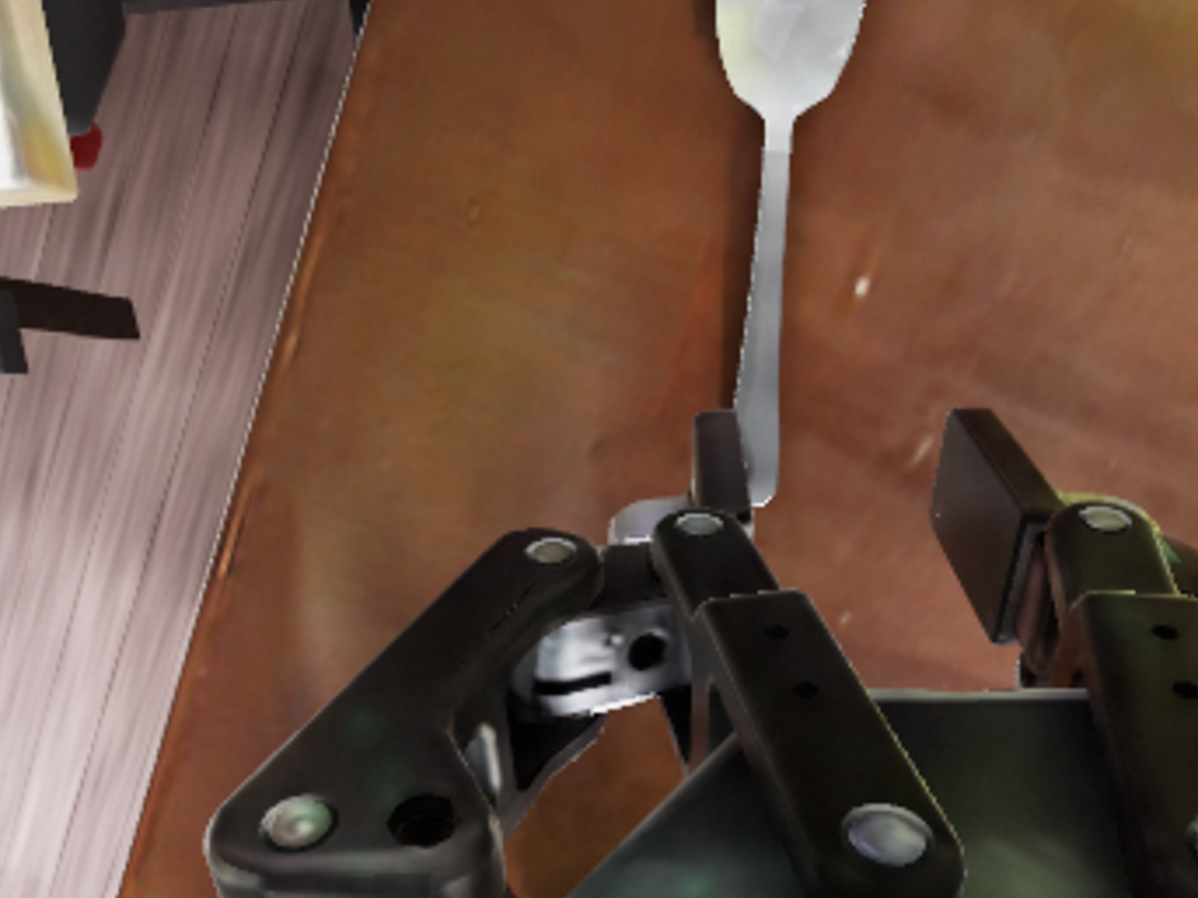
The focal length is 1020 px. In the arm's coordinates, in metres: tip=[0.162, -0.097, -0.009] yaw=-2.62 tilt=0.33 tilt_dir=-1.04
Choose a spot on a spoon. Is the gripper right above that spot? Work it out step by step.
Spoon: at (815, 33)
Going straight down, the gripper lands at: (783, 424)
Gap right in the picture ≈ 0.005 m
Gap up in the picture ≈ 0.080 m
Picture right, in the arm's axes = (cos(yaw), sin(yaw)) = (cos(-2.62), sin(-2.62)) = (-0.867, -0.498)
Picture up, in the arm's axes = (-sin(yaw), cos(yaw)) = (0.498, -0.867)
Move = gap right × picture right + gap up × picture up = 0.005 × (-0.867, -0.498) + 0.080 × (0.498, -0.867) = (0.036, -0.072) m
Target = tip + move = (0.162, -0.097) + (0.036, -0.072) = (0.198, -0.169) m
Length of the move = √(0.036² + (-0.072)²) = 0.080 m
Lined up (within 0.02 m)? 0.080 ≥ 0.02, so no
